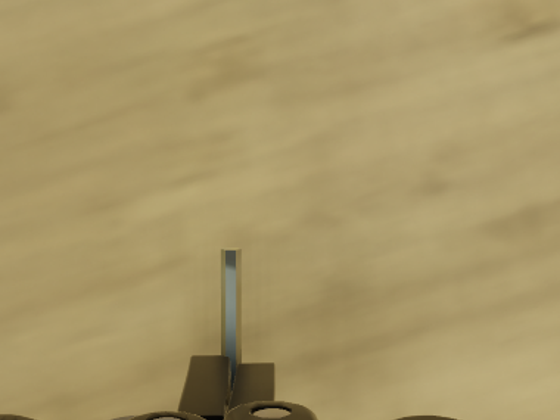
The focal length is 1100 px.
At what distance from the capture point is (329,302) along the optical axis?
21.8cm

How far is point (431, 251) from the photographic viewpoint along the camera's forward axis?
21.7 cm

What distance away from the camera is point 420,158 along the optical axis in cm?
21.4

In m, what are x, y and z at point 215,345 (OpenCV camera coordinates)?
(-0.013, 0.027, 0.219)

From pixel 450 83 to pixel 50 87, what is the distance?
77 millimetres

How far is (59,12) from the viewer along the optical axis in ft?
0.692

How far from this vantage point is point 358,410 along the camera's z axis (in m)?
0.221

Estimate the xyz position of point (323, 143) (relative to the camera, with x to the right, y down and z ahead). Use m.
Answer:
(0.008, -0.013, 0.214)

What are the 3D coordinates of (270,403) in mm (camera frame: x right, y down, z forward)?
(-1, 25, 145)

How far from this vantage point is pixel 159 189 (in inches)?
8.47

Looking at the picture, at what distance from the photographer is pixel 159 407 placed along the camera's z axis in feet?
0.724

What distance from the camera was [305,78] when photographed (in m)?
0.212

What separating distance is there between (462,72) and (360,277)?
4.5 centimetres

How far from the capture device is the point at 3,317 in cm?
21.8

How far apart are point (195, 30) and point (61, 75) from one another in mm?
28

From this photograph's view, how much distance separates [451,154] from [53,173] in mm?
78

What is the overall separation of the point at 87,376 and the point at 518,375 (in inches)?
3.38
